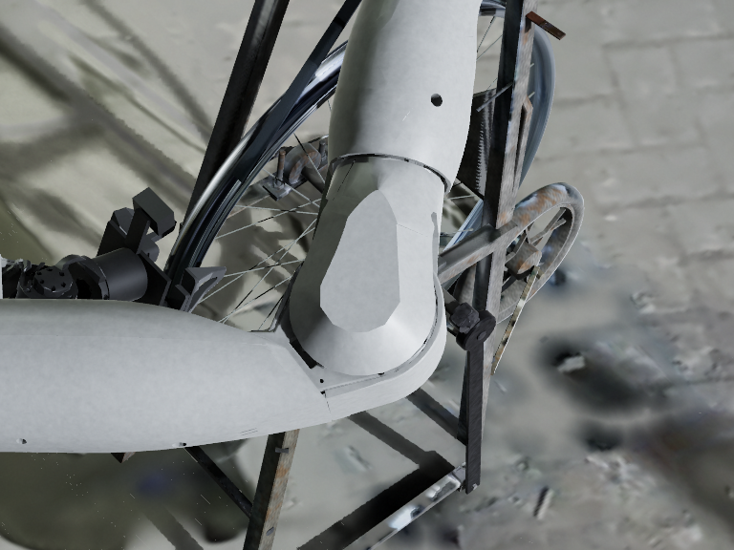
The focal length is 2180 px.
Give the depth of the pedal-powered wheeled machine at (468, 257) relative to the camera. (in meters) 2.63 m
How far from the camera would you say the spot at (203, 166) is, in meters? 2.53 m
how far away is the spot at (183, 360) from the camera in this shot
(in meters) 1.56 m
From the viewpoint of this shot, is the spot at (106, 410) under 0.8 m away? No
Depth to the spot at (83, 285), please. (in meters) 2.29 m
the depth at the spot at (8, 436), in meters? 1.58 m
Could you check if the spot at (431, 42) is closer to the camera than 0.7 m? No
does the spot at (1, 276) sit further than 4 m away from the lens No
